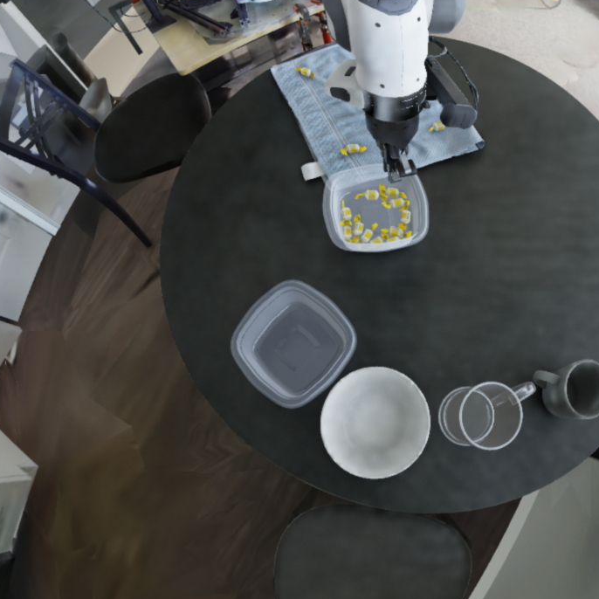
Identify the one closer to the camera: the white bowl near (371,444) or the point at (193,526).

The white bowl near (371,444)

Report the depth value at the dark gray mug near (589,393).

53.0 cm

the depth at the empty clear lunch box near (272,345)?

69.6 cm

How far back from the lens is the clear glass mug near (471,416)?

58.8 cm

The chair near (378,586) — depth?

77.4 cm

